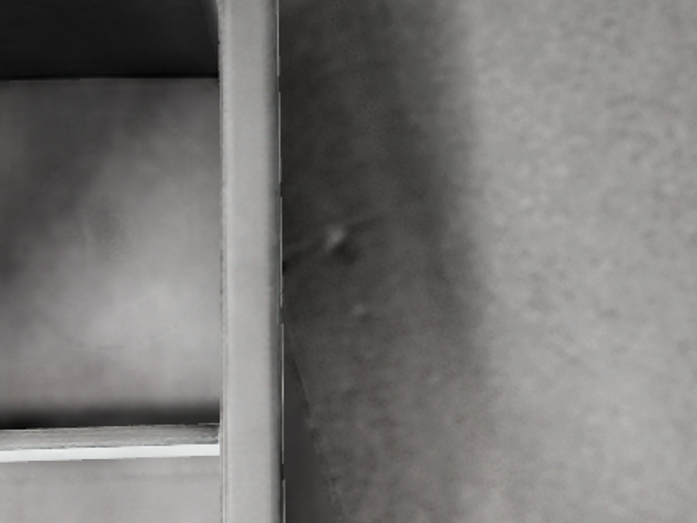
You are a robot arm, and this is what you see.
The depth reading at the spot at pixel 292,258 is 0.247 meters.
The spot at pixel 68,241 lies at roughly 0.244 meters from the camera.
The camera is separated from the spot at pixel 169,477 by 0.235 meters.
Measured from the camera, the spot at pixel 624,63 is 0.255 meters away.
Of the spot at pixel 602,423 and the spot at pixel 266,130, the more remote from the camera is the spot at pixel 602,423.
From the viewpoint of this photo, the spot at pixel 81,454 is 0.220 meters away.
